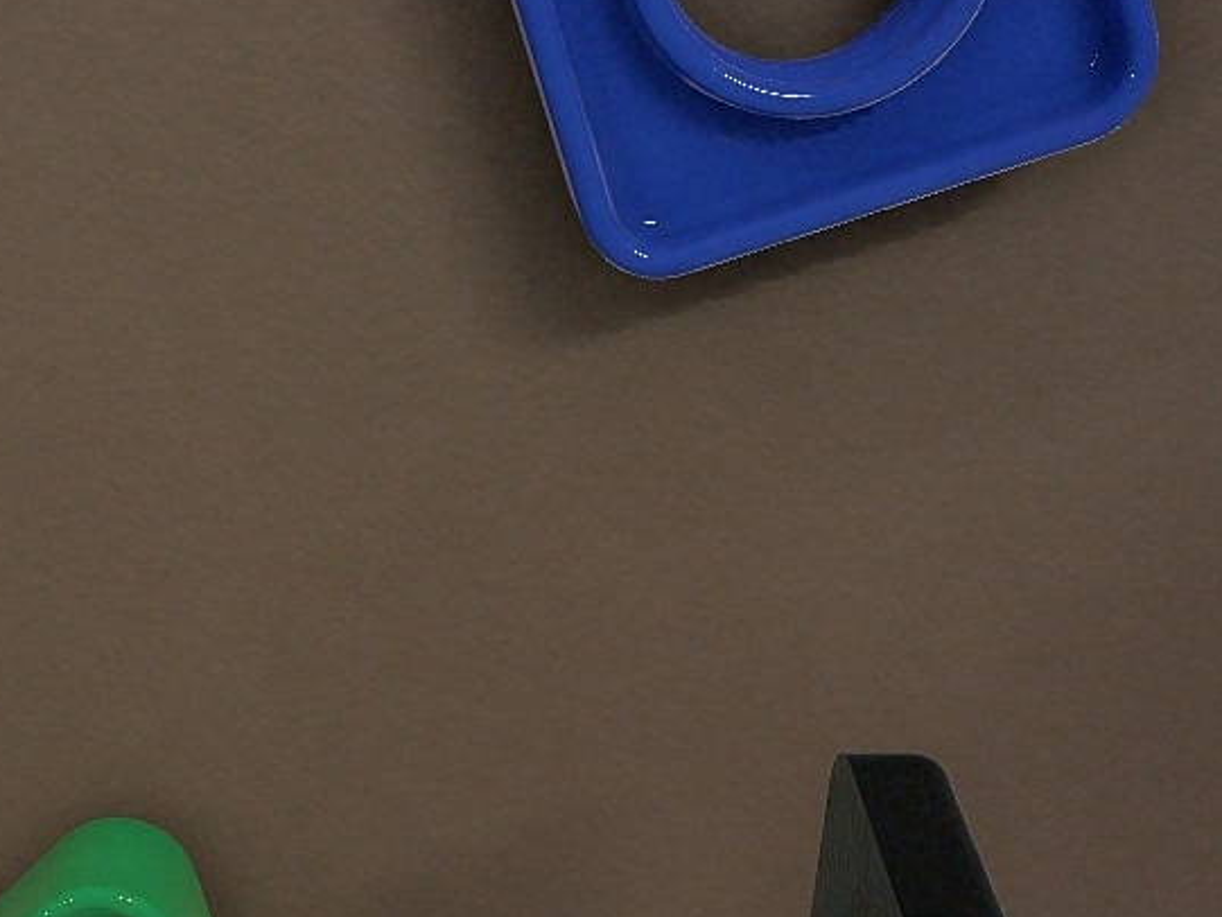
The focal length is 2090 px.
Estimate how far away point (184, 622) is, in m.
0.184
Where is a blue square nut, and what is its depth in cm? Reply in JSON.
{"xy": [651, 132], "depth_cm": 15.8}
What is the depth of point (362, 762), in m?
0.189
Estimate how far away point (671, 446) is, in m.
0.178
